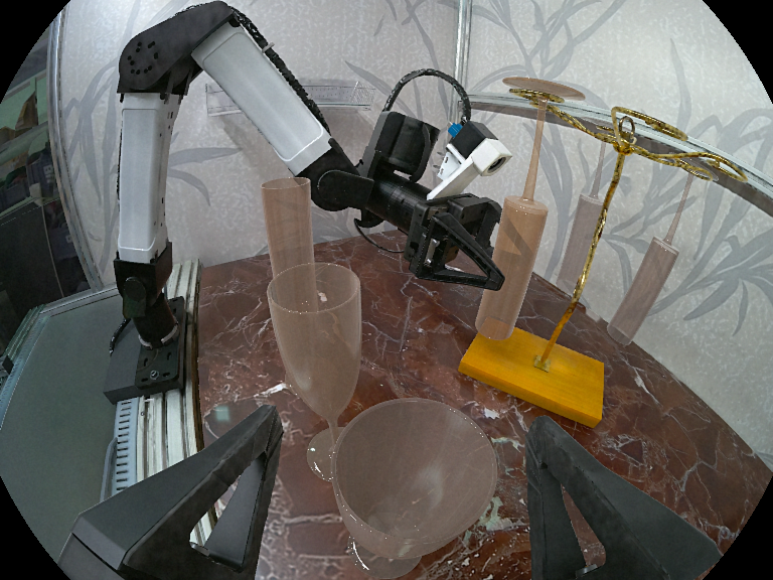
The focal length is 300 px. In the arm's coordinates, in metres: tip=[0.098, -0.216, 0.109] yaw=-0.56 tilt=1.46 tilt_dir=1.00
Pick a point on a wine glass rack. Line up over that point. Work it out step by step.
Wine glass rack: pixel (573, 385)
Where the gripper would land: (389, 503)
Error right in the image ≈ 0.245 m
Error up in the image ≈ 0.170 m
Image right, in the arm's axes = (cos(yaw), sin(yaw)) = (cos(-0.56), sin(-0.56)) = (0.847, -0.531)
Image up, in the arm's axes = (-sin(yaw), cos(yaw)) = (0.531, 0.847)
Move = error right × image right + error up × image up = 0.245 × (0.847, -0.531) + 0.170 × (0.531, 0.847) = (0.298, 0.014) m
Goal = tip + move = (0.098, -0.216) + (0.298, 0.014) = (0.396, -0.202) m
Length of the move = √(0.298² + 0.014²) = 0.298 m
Lined up already (within 0.02 m)? 0.298 ≥ 0.02, so no
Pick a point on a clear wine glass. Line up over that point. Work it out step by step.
Clear wine glass: pixel (520, 225)
Where the gripper would land: (389, 503)
Error right in the image ≈ 0.093 m
Error up in the image ≈ 0.173 m
Image right, in the arm's axes = (cos(yaw), sin(yaw)) = (cos(-0.56), sin(-0.56)) = (0.847, -0.531)
Image up, in the arm's axes = (-sin(yaw), cos(yaw)) = (0.531, 0.847)
Move = error right × image right + error up × image up = 0.093 × (0.847, -0.531) + 0.173 × (0.531, 0.847) = (0.171, 0.097) m
Goal = tip + move = (0.098, -0.216) + (0.171, 0.097) = (0.269, -0.119) m
Length of the move = √(0.171² + 0.097²) = 0.197 m
Lined up already (within 0.02 m)? 0.197 ≥ 0.02, so no
